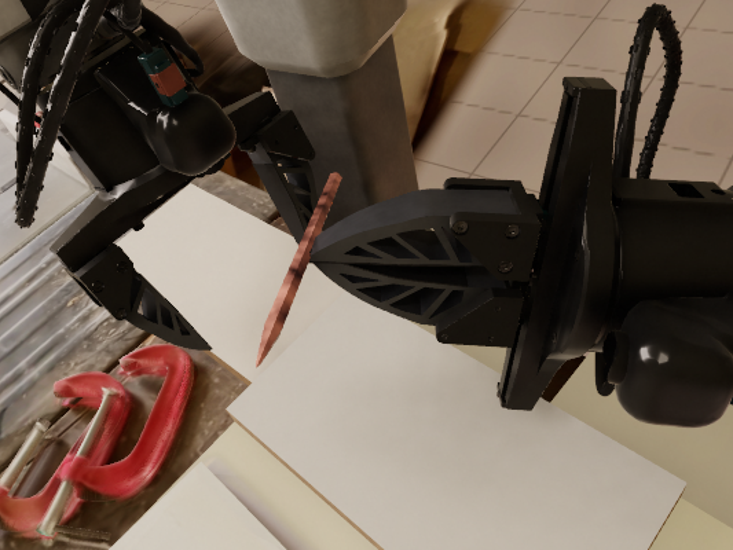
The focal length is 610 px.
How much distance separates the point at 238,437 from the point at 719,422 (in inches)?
11.49

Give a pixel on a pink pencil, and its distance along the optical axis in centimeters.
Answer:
(304,246), 25.3 centimeters

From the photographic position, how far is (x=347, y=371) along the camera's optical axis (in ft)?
1.303

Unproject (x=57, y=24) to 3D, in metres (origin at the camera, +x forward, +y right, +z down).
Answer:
(0.246, -0.127, -0.103)

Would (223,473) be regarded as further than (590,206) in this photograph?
Yes

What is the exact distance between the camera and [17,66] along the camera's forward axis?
0.268 meters

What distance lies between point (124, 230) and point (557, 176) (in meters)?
0.213

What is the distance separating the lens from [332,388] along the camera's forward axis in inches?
15.40

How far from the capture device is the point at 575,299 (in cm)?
23.0

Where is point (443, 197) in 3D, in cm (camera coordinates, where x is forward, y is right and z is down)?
(24.8, 3.1, -3.1)

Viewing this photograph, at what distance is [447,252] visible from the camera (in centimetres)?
24.2

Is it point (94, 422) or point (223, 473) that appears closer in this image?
point (223, 473)

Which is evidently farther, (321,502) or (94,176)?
(321,502)

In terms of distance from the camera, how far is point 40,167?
9.32 inches

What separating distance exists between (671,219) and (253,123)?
0.733 ft

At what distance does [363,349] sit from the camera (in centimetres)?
40.6

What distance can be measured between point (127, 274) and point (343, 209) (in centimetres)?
41.8

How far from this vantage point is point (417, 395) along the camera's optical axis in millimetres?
377
